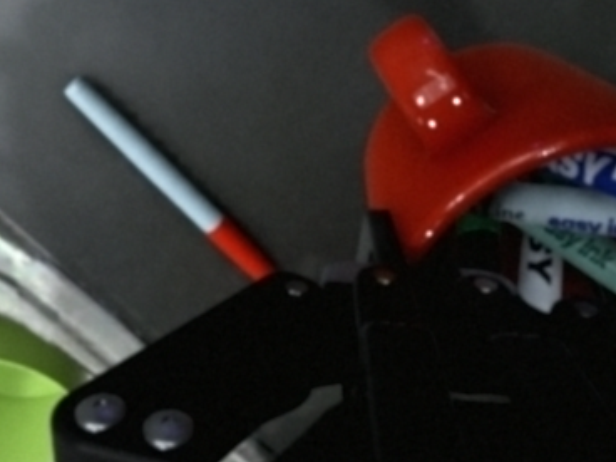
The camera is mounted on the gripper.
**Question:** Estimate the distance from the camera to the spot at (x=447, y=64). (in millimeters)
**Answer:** Depth: 146mm.

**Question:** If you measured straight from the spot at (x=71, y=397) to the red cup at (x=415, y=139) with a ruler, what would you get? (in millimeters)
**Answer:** Looks like 117mm.

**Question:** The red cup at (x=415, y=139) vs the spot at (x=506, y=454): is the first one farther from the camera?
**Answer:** yes

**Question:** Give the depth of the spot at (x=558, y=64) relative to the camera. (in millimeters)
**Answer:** 178mm from the camera.

